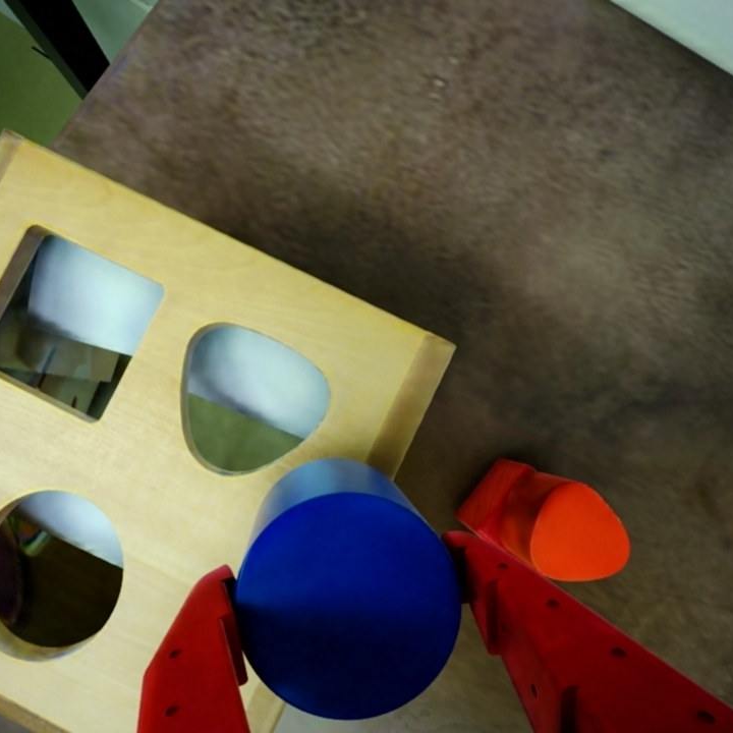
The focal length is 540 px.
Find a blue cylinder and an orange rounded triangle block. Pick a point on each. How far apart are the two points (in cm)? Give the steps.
Blue cylinder: at (329, 567), depth ≈ 8.6 cm
Orange rounded triangle block: at (544, 515), depth ≈ 20.2 cm
Offset across the image ≈ 8.9 cm
Depth offset = 20.2 - 8.6 = 11.6 cm
Distance = sqrt(offset across the image^2 + depth offset^2) = sqrt(8.9^2 + 11.6^2) = 14.6 cm
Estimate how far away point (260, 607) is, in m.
0.086
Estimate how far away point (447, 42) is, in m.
0.295
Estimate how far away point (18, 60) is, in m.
1.081
